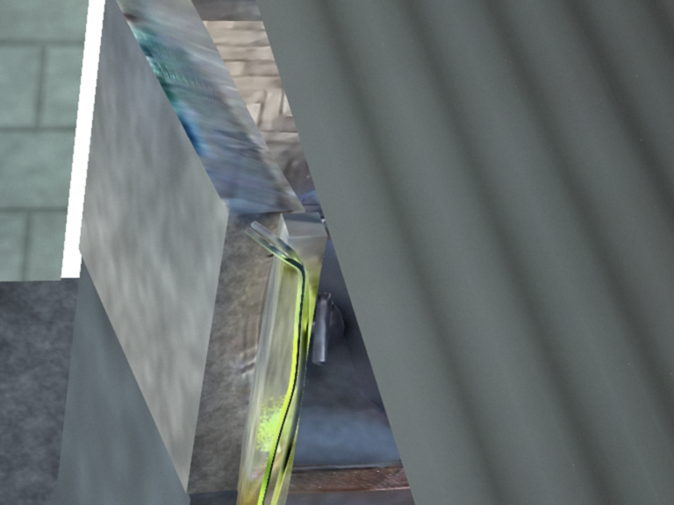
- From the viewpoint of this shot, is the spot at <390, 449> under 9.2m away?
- Yes
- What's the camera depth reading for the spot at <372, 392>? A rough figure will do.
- Approximately 3.9m
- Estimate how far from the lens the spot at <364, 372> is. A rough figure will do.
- Approximately 3.9m
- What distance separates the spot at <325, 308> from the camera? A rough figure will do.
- Approximately 3.9m
